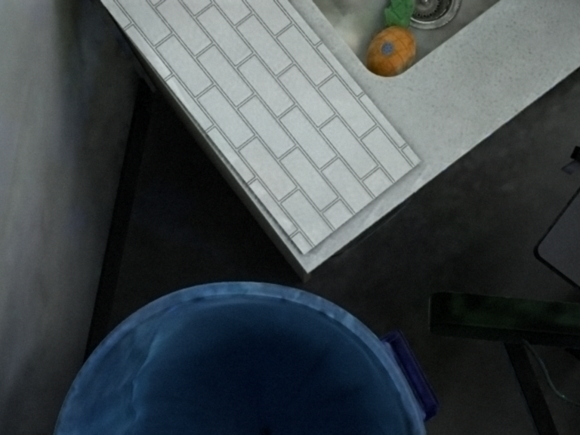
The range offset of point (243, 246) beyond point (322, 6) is 2.2ft.
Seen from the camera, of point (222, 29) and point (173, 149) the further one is point (173, 149).
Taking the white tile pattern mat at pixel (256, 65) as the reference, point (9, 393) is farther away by 0.7ft.
